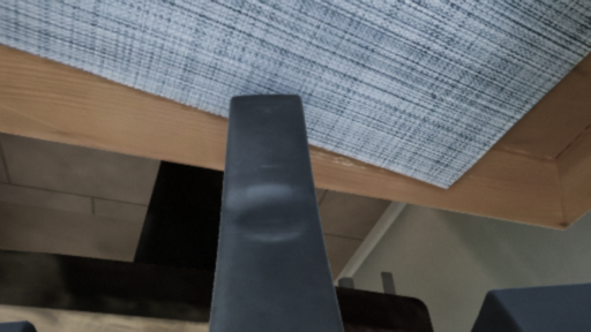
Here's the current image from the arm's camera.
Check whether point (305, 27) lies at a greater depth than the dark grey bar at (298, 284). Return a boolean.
True
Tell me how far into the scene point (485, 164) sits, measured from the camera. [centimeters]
34.7 centimeters
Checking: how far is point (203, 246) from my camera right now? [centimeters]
46.5 centimeters
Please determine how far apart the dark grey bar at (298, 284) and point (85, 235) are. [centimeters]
149.8 centimeters
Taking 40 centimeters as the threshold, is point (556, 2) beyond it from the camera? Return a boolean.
False
